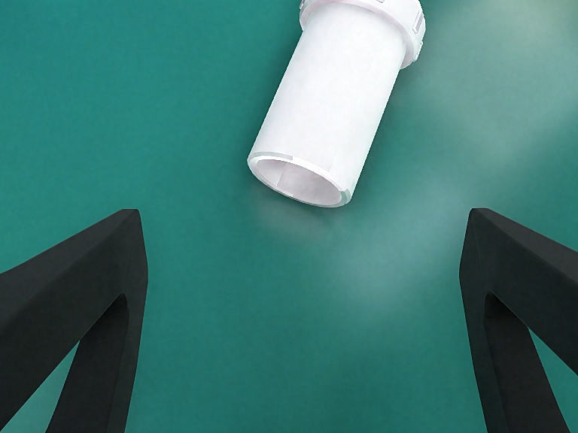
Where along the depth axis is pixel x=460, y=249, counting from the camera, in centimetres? 16.0 centimetres.
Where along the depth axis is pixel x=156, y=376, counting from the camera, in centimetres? 14.6 centimetres.
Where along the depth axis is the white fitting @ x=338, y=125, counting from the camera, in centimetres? 14.3 centimetres.
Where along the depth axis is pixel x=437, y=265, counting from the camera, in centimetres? 15.8 centimetres.
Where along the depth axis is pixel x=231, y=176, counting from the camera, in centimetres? 16.4 centimetres.
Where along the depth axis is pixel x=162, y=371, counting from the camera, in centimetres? 14.6 centimetres.
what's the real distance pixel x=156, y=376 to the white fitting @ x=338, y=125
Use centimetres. 6.6 centimetres.
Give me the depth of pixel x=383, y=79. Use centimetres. 15.1 centimetres.
